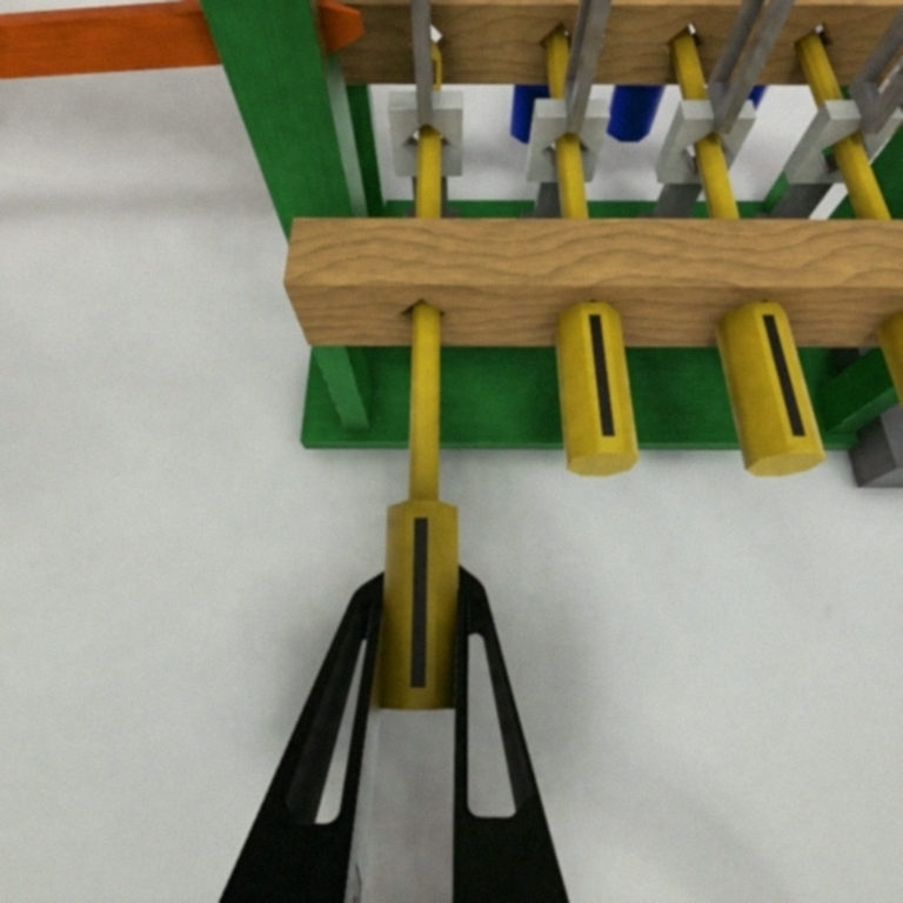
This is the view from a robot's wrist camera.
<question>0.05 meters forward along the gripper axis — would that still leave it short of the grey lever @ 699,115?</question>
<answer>yes</answer>
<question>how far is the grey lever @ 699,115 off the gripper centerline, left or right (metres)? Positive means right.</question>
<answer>0.081</answer>
